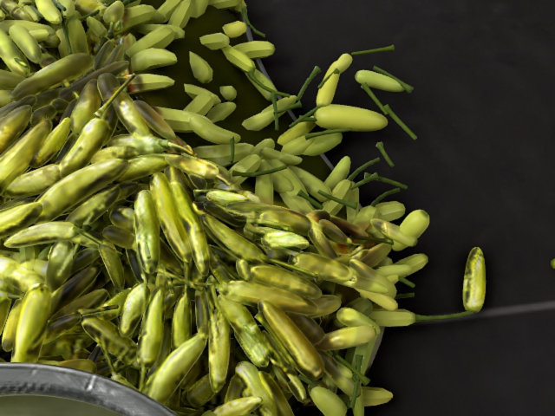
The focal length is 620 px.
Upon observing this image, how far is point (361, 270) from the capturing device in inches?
12.58

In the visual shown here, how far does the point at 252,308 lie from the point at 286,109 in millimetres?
134

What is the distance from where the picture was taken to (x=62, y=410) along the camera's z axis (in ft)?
0.964

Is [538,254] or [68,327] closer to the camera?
[68,327]

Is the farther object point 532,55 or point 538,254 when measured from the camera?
point 532,55

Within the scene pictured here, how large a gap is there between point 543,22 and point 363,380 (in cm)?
30.0

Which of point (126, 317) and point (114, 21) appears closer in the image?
point (126, 317)

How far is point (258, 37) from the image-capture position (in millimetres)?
447

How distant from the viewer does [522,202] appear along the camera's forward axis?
387 millimetres

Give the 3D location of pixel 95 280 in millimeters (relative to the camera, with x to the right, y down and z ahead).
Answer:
(-96, 38, 327)

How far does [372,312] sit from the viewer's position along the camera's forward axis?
1.112ft

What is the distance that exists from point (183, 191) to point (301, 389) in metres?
0.116

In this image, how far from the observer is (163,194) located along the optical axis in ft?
1.020

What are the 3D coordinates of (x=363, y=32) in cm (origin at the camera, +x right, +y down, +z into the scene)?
(6.2, -12.7, 44.9)

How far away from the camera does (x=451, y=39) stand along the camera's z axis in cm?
44.5

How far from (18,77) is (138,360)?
0.162m

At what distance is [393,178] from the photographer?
395 mm
